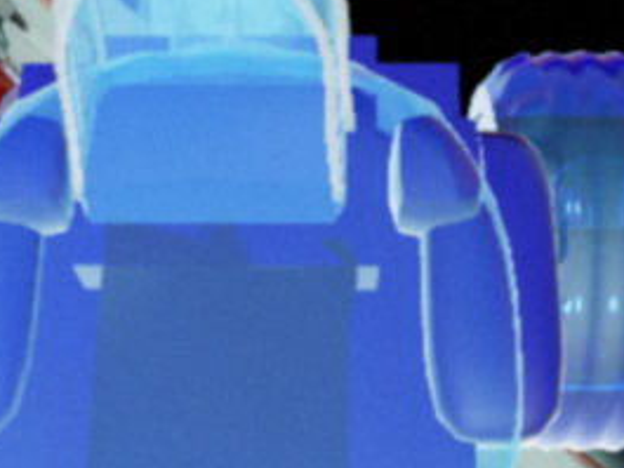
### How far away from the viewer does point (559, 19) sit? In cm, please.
31.1

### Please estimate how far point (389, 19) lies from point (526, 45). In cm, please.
3.8

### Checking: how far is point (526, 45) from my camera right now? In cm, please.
30.9

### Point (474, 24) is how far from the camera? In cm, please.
31.0

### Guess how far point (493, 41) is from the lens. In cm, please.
31.0

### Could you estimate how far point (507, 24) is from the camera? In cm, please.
31.1

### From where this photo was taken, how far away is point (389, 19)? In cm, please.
31.0

